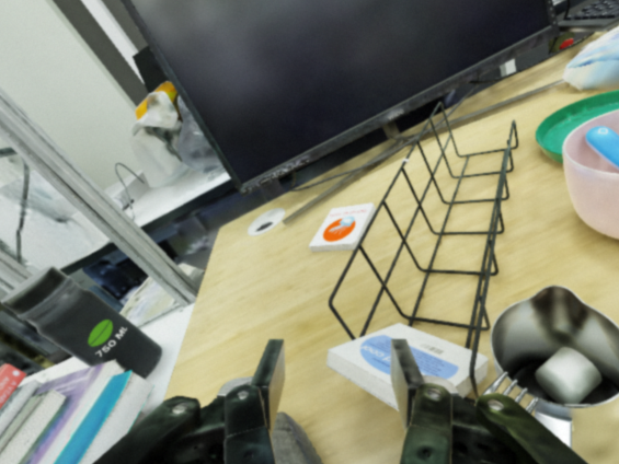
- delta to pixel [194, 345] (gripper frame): 21.3 cm to the left, 16.0 cm down, 29.4 cm forward
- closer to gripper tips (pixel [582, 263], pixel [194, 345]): pixel [582, 263]
